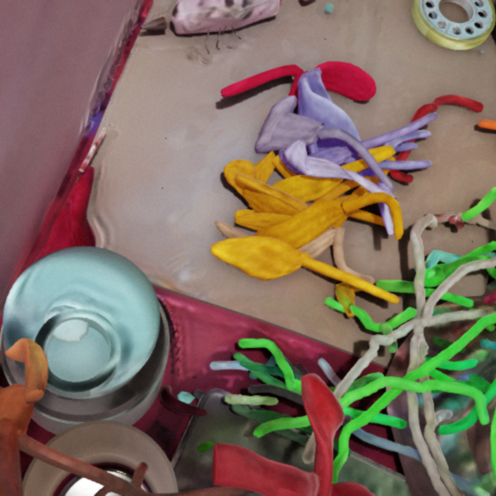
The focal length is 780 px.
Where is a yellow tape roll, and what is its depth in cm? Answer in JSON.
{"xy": [441, 35], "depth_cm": 53.7}
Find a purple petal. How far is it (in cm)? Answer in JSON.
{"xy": [299, 163], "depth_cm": 45.2}
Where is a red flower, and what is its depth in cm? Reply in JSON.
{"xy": [353, 82], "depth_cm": 50.3}
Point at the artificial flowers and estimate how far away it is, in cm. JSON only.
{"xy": [5, 426], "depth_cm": 25.2}
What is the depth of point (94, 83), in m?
0.469
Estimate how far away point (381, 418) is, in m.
0.410
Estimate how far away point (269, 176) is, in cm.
48.6
